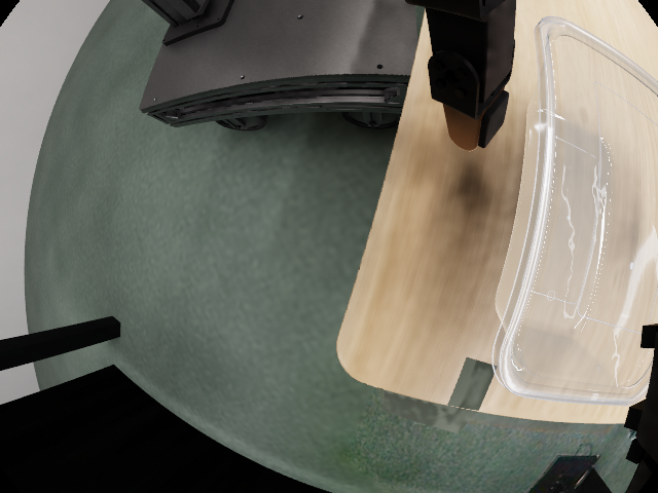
Let me know the depth of the spot at [206, 26]. I need it in millimeters. Tell me briefly.
Answer:
Depth: 414mm.
The spot at [339, 435] — depth? I need it in millimeters. Tell me briefly.
Answer:
Depth: 772mm.
Looking at this photo, what's the depth of the spot at [320, 154]? I need it in millimeters. Tell me briefly.
Answer:
About 785mm from the camera.
Which is the more distant of the spot at [265, 113] and the spot at [246, 144]? Tell me briefly.
Answer:
That would be the spot at [246, 144].
I want to know how far the spot at [300, 342] is from the camera. I need it in millimeters. Tell me briefly.
Answer:
The depth is 800mm.
What's the distance from my viewpoint to the spot at [506, 408]? I need it in millimeters. Tell me briefly.
Answer:
It's roughly 127mm from the lens.
